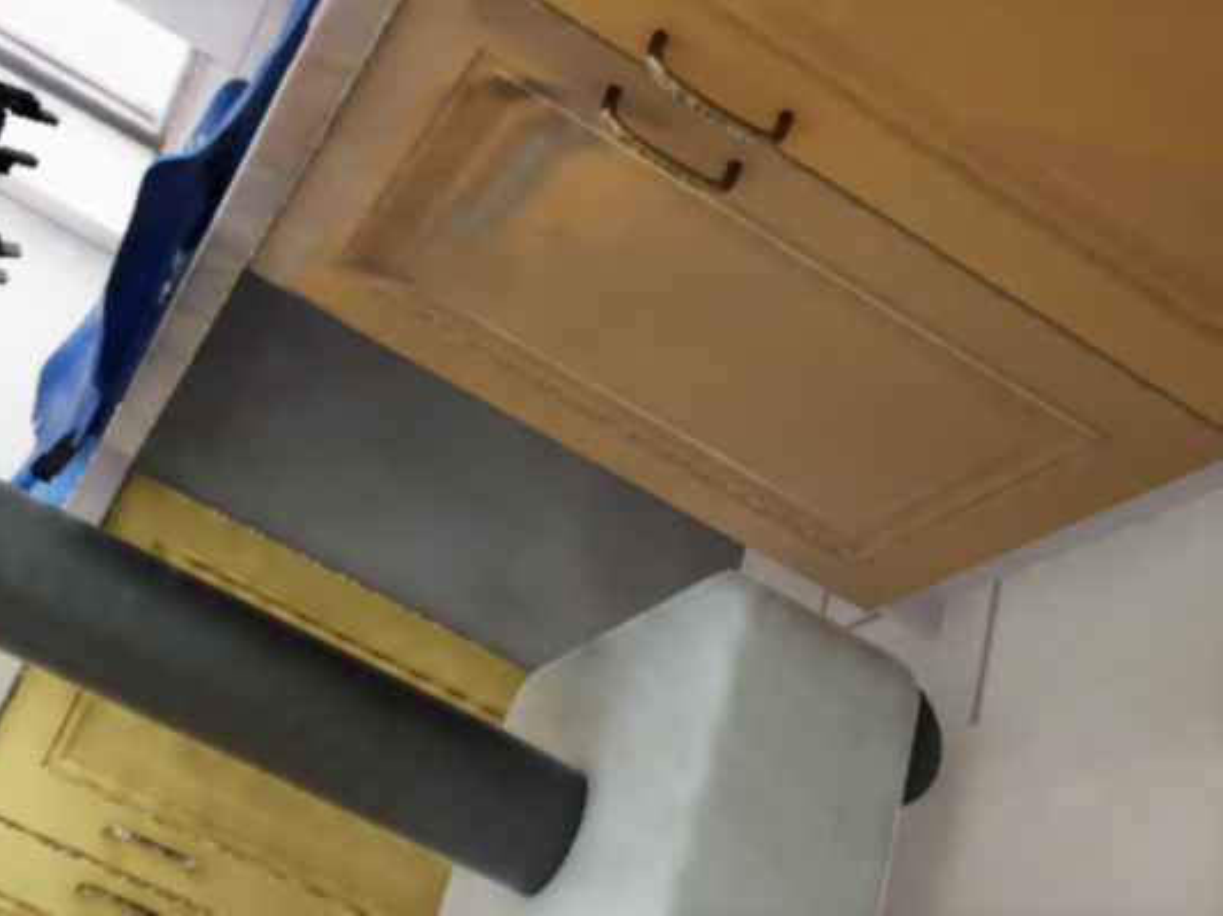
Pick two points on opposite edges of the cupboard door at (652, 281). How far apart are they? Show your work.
Actual size ≈ 66.7 cm
Edges: (341, 104), (1075, 523)
Apparent size = √((1075 - 341)² + (523 - 104)²) = 845 px
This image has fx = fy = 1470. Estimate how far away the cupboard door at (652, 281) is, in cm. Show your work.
Depth = focal length · actual size / apparent size = 1470 · 66.7 / 845 = 116.0 cm
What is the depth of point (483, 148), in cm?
105.5
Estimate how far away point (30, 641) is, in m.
1.207
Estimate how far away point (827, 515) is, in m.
1.303
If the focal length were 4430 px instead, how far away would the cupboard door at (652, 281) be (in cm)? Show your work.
Depth = focal length · actual size / apparent size = 4430 · 66.7 / 845 = 349.7 cm
